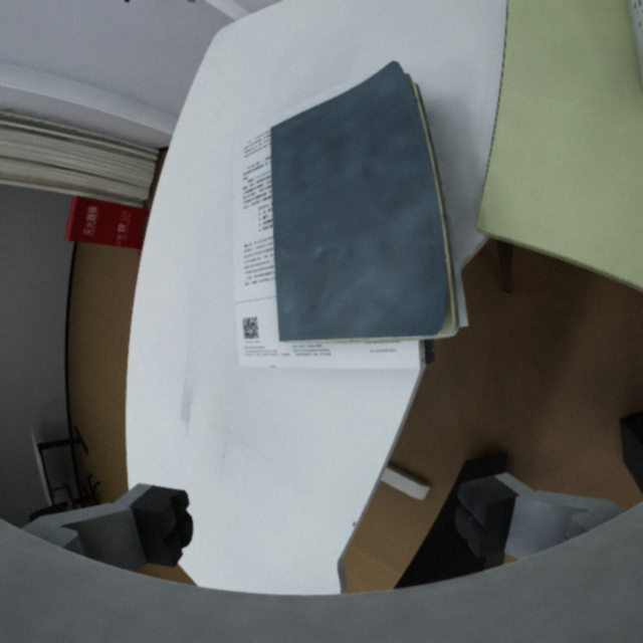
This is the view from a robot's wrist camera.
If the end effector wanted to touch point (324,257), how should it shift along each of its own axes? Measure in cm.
0.3 centimetres right; 11.0 centimetres up; 16.2 centimetres forward.

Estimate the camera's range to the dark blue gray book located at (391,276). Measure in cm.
About 21.6 centimetres.

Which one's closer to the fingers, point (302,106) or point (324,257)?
Point (324,257).

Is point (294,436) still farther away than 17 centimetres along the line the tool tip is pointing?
Yep.

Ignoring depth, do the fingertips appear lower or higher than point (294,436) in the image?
Lower.

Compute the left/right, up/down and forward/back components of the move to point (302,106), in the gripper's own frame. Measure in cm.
1.7 centimetres left; 27.2 centimetres up; 17.9 centimetres forward.

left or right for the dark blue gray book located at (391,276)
Right.

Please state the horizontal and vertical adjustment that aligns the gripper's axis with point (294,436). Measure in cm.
2.7 centimetres left; 6.3 centimetres down.

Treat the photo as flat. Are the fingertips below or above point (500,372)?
Below.

